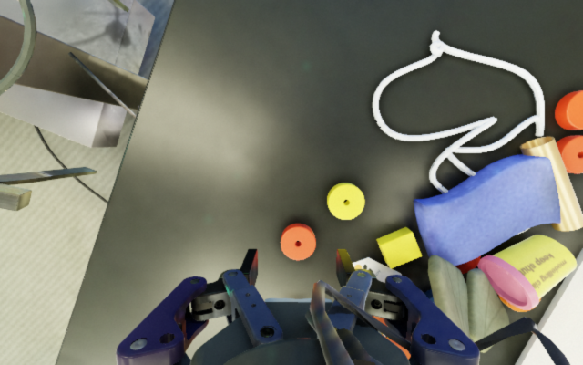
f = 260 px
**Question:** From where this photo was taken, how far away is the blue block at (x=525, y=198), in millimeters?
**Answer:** 229 mm.

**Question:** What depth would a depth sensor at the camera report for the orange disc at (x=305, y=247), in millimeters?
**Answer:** 249 mm.

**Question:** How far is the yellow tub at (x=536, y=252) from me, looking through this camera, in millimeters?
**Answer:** 227 mm.

